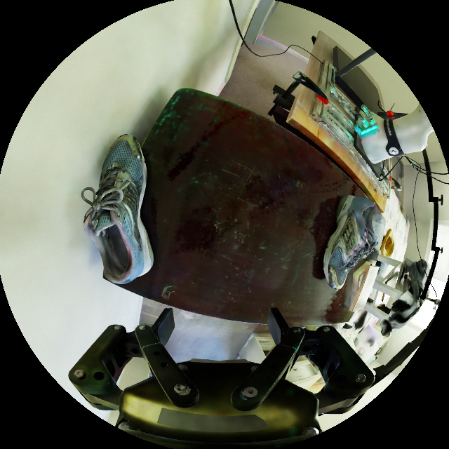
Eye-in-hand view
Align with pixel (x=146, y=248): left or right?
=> left
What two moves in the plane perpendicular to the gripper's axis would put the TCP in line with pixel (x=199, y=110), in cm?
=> 5.1 cm left and 32.9 cm up
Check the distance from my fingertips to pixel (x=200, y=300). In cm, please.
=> 20.7 cm
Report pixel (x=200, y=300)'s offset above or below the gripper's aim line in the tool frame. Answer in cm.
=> 8.3 cm down
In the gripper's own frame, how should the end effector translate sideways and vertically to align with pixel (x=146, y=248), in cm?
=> 13.4 cm left and 4.0 cm up
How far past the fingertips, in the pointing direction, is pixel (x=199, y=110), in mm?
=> 136 mm
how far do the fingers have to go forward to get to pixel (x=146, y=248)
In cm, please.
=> 11.9 cm
